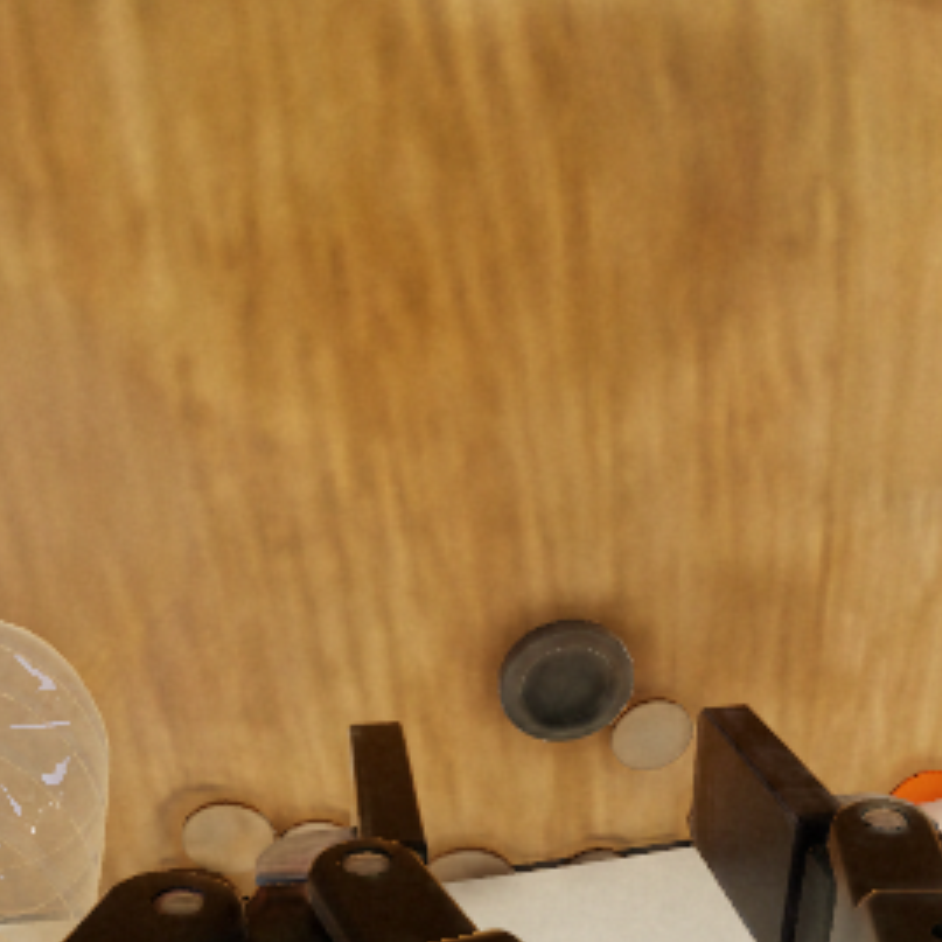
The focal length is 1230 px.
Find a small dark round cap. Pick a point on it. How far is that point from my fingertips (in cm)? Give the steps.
Where the fingertips would meet: pixel (548, 774), depth ≈ 16.9 cm
Small dark round cap: pixel (555, 677), depth ≈ 24.0 cm
Forward = object depth - fingertip depth = 24.0 - 16.9 = 7.1 cm
Right of the fingertips ≈ 1.3 cm
Down from the fingertips ≈ -0.6 cm
Distance = √(forward² + right² + down²) = √(7.1² + 1.3² + (-0.6)²) = 7.2 cm
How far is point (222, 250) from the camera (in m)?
0.203
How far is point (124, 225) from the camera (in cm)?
20.0
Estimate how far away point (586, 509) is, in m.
0.228
